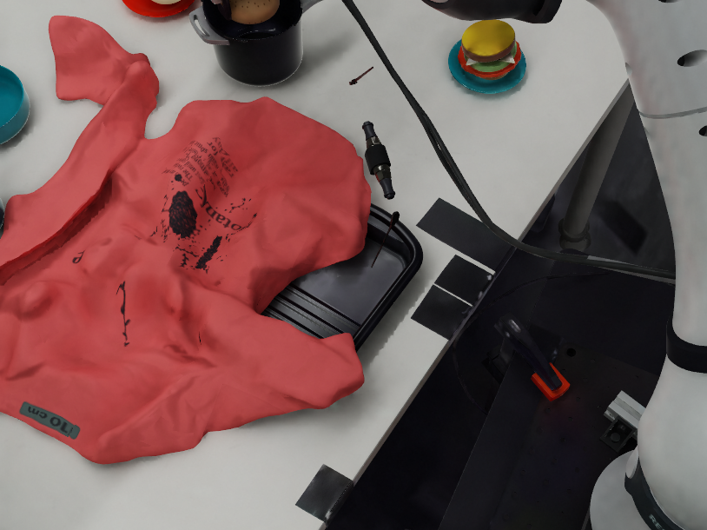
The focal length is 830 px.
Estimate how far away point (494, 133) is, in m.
1.03
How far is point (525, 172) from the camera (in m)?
1.01
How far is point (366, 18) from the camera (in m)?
1.09
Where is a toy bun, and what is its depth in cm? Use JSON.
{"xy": [252, 0], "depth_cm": 94.9}
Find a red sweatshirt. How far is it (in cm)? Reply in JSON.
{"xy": [219, 208], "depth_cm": 93.4}
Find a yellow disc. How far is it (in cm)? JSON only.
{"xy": [493, 42], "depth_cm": 102.1}
